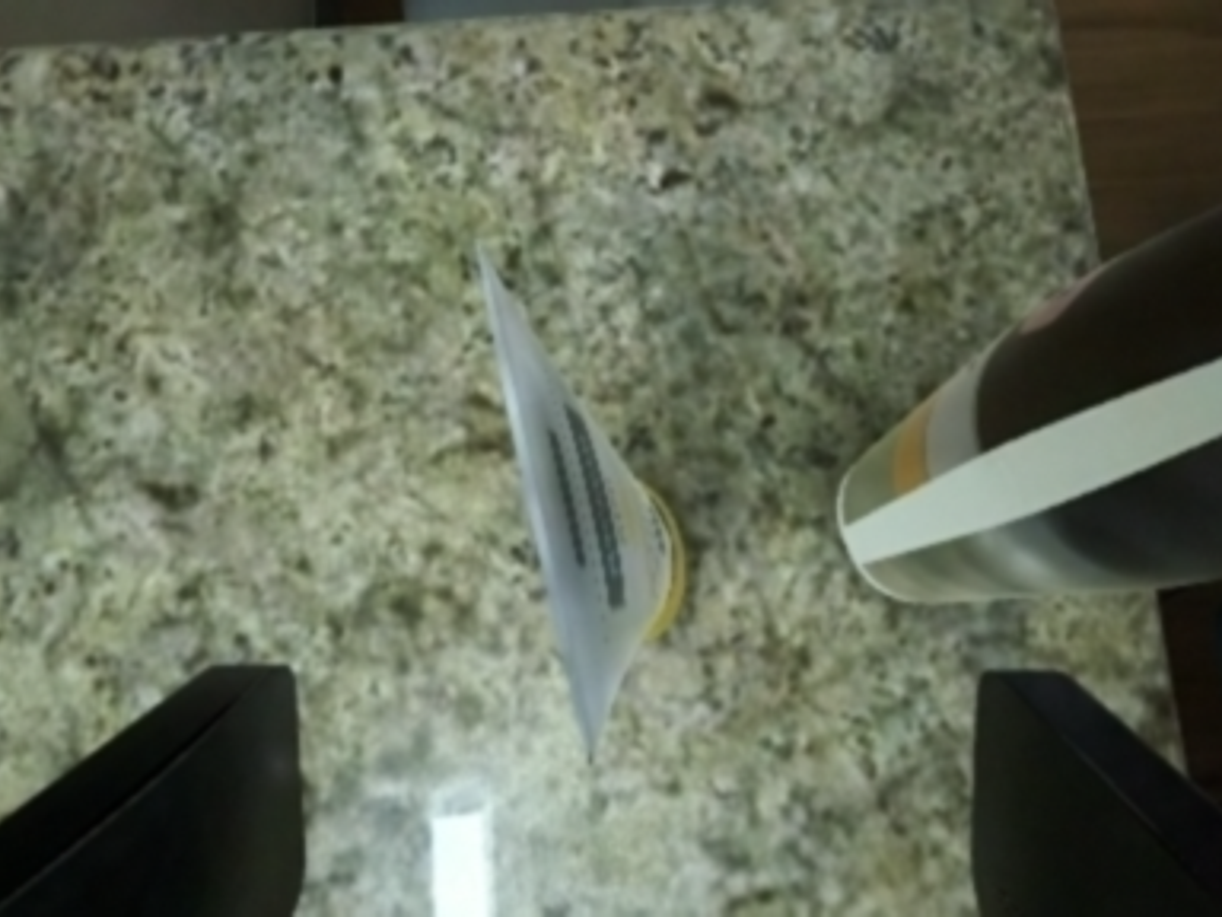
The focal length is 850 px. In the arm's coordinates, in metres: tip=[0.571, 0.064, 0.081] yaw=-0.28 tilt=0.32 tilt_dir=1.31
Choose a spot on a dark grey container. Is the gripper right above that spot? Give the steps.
Dark grey container: pixel (1093, 396)
Going straight down, the gripper lands at: (659, 658)
Gap right in the picture ~ 0.056 m
Gap up in the picture ~ 0.040 m
Picture right, in the arm's axes = (cos(yaw), sin(yaw)) = (cos(-0.28), sin(-0.28)) = (0.961, -0.276)
Picture up, in the arm's axes = (-sin(yaw), cos(yaw)) = (0.276, 0.961)
Move = gap right * picture right + gap up * picture up = 0.056 * (0.961, -0.276) + 0.040 * (0.276, 0.961) = (0.065, 0.023) m
Goal = tip + move = (0.571, 0.064) + (0.065, 0.023) = (0.636, 0.087) m
Distance to move = sqrt(0.065**2 + 0.023**2) = 0.069 m
Lined up (within 0.02 m)? 0.069 >= 0.02, so no
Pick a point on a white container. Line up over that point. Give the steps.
White container: pixel (580, 482)
Going straight down, the gripper lands at: (659, 658)
Gap right in the picture ~ -0.010 m
Gap up in the picture ~ 0.030 m
Picture right, in the arm's axes = (cos(yaw), sin(yaw)) = (cos(-0.28), sin(-0.28)) = (0.961, -0.276)
Picture up, in the arm's axes = (-sin(yaw), cos(yaw)) = (0.276, 0.961)
Move = gap right * picture right + gap up * picture up = -0.010 * (0.961, -0.276) + 0.030 * (0.276, 0.961) = (-0.001, 0.032) m
Goal = tip + move = (0.571, 0.064) + (-0.001, 0.032) = (0.570, 0.096) m
Distance to move = sqrt((-0.001)**2 + 0.032**2) = 0.032 m
Lined up already (within 0.02 m)? 0.032 >= 0.02, so no
